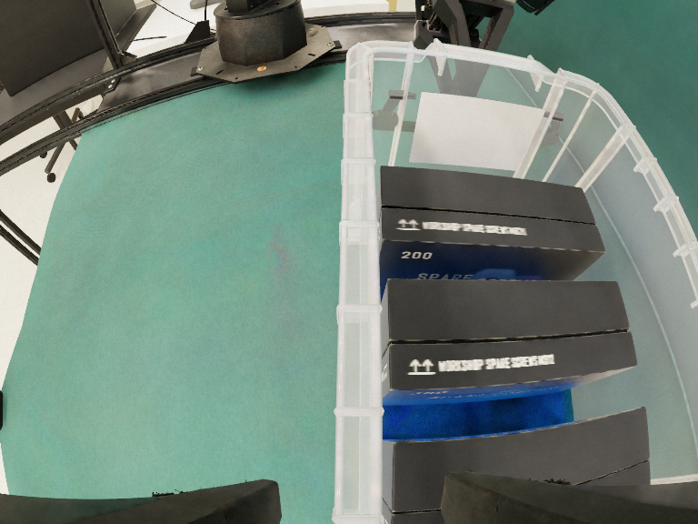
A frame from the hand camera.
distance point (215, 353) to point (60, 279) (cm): 21.8
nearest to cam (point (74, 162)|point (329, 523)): point (329, 523)
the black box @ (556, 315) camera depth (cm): 15.1
